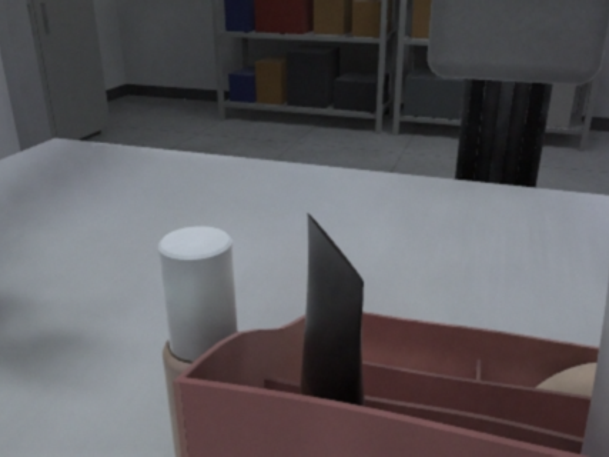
Q: Checking: how far is the foundation tube at (x=330, y=293) from my camera right now, in cm? Return JSON.
A: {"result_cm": 15}
Q: Checking: how far is the spot at (x=91, y=450) from my camera right now, in cm? Return JSON.
A: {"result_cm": 28}
Q: Checking: how far is the spot at (x=452, y=50) from my camera right now, in cm? Return JSON.
A: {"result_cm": 60}
Q: Checking: how far is the spot at (x=19, y=210) from my camera right now, in cm? Return JSON.
A: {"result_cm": 54}
